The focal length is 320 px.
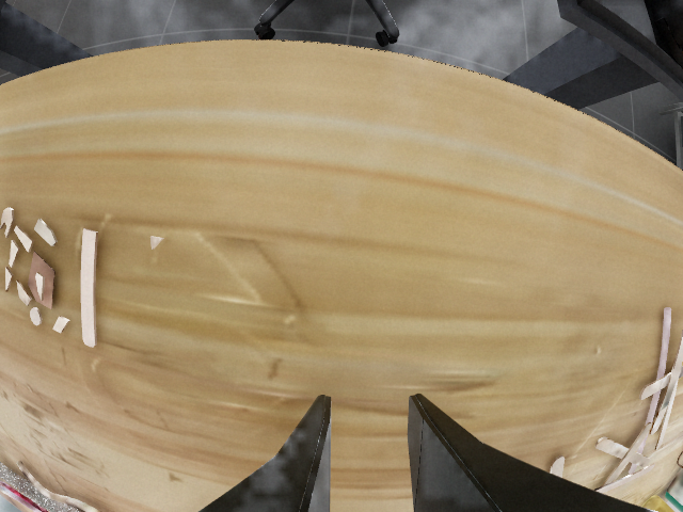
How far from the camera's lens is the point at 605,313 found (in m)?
0.126

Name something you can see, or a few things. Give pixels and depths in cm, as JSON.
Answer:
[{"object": "short wooden stick", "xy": [89, 339], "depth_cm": 11.3}, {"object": "popsicle stick", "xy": [610, 486], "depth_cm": 14.1}, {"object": "cream pipe cleaner", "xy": [79, 502], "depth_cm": 12.1}]

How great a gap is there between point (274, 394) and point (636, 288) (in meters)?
0.199

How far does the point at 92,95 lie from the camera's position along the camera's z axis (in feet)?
0.329

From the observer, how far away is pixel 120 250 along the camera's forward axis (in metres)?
0.111

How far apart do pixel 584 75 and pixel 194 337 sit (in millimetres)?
334

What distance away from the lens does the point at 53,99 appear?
9.8 cm

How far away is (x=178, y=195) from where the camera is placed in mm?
109

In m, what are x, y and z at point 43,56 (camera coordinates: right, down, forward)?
(-0.356, -0.239, 0.205)

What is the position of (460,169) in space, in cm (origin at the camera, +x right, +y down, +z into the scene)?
(4.5, -3.3, 11.3)

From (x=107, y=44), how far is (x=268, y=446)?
4.232ft

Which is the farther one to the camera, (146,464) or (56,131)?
(146,464)

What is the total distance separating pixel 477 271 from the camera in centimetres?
11.9

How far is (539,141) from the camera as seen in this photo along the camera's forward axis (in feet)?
0.370

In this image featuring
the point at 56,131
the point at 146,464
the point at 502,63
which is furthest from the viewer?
the point at 502,63

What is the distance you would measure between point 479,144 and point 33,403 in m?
0.286

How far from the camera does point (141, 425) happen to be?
12.2 centimetres

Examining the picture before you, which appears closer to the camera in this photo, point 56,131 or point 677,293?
point 56,131
